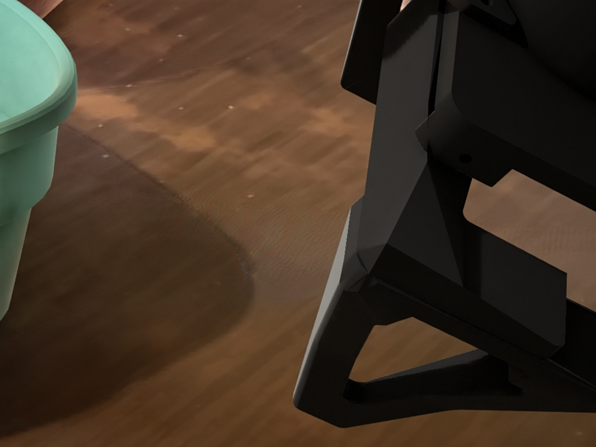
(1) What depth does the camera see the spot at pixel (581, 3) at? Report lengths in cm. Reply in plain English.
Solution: 38.9 cm, roughly.
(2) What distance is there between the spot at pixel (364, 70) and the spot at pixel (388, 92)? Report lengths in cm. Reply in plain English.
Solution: Roughly 10.7 cm.
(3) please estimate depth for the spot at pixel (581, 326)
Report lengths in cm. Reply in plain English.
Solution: Close to 41.0 cm.
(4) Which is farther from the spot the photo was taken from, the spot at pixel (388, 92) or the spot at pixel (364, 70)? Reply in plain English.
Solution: The more distant is the spot at pixel (364, 70).
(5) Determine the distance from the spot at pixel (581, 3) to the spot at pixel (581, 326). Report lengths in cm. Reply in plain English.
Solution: Looks like 6.8 cm.
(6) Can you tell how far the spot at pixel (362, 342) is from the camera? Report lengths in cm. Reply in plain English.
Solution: 41.5 cm, roughly.
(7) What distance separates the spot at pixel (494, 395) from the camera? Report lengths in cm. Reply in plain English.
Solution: 42.1 cm from the camera.
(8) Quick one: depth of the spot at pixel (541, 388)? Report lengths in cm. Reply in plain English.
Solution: Its depth is about 40.7 cm.
